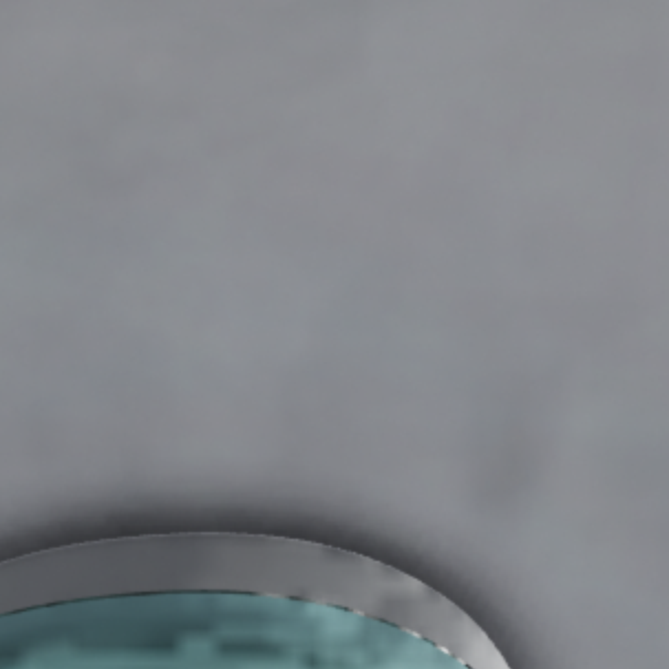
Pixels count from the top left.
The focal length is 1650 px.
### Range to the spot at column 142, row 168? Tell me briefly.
That's 13.7 cm.

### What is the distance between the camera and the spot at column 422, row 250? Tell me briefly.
Around 14.0 cm.

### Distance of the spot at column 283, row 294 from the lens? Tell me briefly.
Around 14.1 cm.

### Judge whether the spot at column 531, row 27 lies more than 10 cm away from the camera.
yes

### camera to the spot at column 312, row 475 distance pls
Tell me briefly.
About 14.7 cm from the camera.

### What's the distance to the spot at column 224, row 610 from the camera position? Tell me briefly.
That's 13.1 cm.

